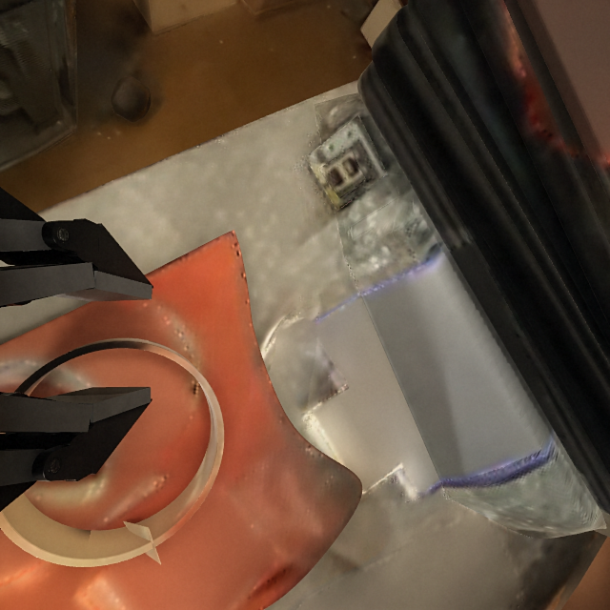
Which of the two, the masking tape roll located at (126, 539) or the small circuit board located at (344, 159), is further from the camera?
the small circuit board
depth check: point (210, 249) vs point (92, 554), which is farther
point (210, 249)
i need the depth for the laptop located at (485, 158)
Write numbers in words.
one hundred eighty-five millimetres
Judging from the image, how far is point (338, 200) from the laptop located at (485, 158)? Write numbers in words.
ninety-six millimetres
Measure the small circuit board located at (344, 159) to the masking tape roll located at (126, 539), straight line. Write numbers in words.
two hundred forty-four millimetres
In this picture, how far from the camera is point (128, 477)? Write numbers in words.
one hundred ninety-five millimetres
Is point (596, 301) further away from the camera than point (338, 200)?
no
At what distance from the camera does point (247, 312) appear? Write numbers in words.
two hundred twenty-six millimetres
